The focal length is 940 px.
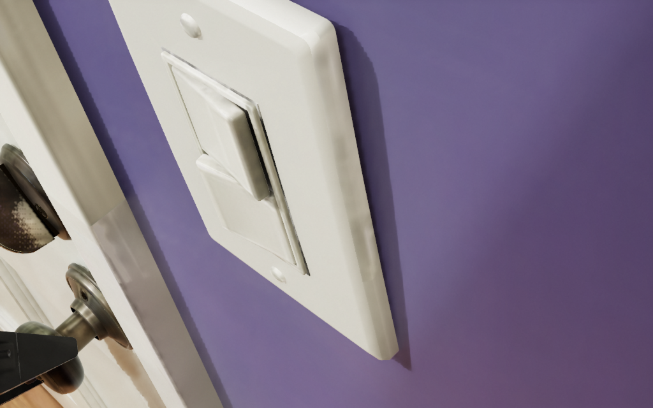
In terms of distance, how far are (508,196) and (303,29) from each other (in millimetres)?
51

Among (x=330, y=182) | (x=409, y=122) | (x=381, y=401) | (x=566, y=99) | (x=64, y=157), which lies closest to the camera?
(x=566, y=99)

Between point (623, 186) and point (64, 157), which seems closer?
point (623, 186)

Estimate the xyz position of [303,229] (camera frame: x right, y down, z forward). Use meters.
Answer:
(-0.006, 0.007, 0.243)

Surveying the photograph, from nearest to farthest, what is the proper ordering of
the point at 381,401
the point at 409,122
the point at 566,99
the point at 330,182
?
the point at 566,99
the point at 409,122
the point at 330,182
the point at 381,401

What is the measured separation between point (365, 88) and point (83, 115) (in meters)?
0.19

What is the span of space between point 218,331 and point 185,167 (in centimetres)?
15.8

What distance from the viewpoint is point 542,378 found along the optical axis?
0.723 ft

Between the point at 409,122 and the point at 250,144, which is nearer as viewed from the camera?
the point at 409,122

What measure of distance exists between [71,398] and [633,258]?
127.0 centimetres

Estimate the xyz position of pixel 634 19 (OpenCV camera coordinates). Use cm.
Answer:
(4.3, -2.6, 13.0)

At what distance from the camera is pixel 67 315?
0.77m

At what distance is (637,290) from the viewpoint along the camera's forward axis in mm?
171

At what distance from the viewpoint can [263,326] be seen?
36.5cm

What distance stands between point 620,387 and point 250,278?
0.541ft

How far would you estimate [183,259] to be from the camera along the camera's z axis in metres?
0.39

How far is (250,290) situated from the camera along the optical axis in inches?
13.62

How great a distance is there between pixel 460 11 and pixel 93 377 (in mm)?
1003

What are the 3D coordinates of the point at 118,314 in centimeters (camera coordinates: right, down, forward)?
(-10.3, 5.5, 46.4)

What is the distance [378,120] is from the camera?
0.20 m

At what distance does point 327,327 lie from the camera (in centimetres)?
31.0

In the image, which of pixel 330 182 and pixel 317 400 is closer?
pixel 330 182

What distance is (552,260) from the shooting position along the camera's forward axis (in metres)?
0.18
